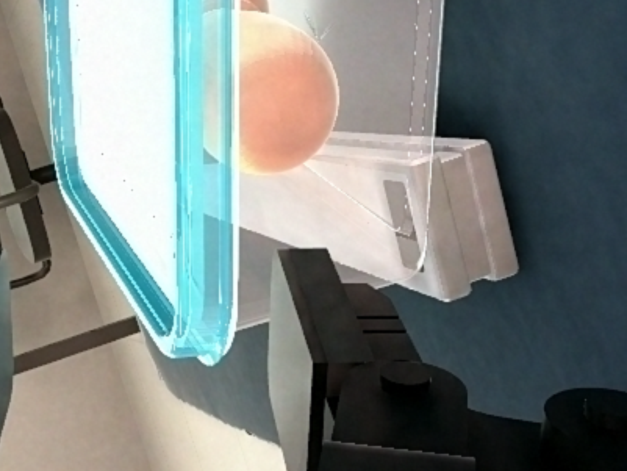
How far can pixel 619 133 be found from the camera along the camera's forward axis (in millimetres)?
222

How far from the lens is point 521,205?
0.856ft

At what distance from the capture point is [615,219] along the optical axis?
231 millimetres

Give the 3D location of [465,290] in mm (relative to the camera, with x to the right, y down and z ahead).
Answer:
(32, 12, 264)

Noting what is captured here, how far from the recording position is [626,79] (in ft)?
0.706

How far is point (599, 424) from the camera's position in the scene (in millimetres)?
114

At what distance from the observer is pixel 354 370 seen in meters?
0.122

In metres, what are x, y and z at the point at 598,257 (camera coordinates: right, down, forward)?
(0.054, 0.004, 0.240)

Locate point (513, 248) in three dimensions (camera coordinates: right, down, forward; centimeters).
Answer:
(4.3, 0.3, 26.7)

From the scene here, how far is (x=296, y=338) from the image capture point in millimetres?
137

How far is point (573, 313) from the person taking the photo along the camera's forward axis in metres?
0.255

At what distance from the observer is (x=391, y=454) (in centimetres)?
9.7

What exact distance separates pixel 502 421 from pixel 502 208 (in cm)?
14.5
